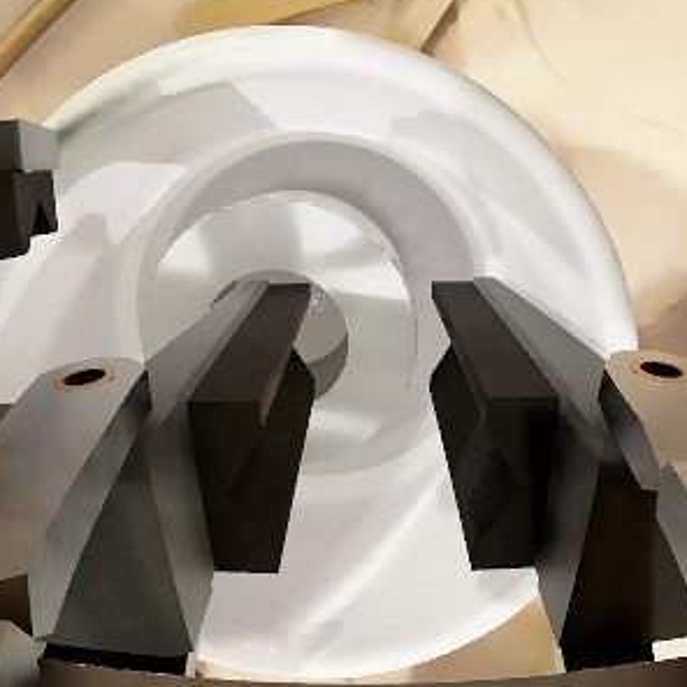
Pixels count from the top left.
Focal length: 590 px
Operator: alignment move for the spot at <428, 5>, in centimeters?
Robot: right by 1.2 centimetres; up by 6.8 centimetres
Operator: How far should the end effector advance along its axis to be level with the spot at <428, 5>, in centimeters?
Robot: approximately 2.7 centimetres
